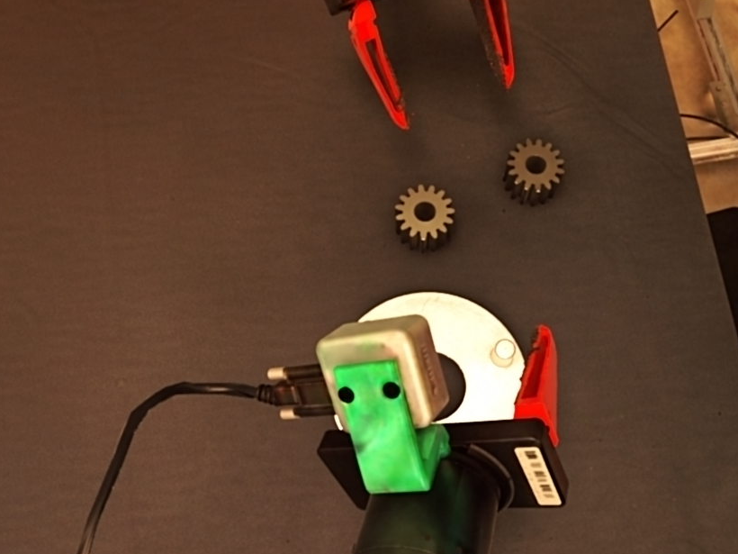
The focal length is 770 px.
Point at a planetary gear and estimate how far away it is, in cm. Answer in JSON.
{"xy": [513, 178], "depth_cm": 56.5}
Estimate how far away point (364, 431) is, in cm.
30.7
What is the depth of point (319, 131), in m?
0.587
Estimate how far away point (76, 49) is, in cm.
59.3
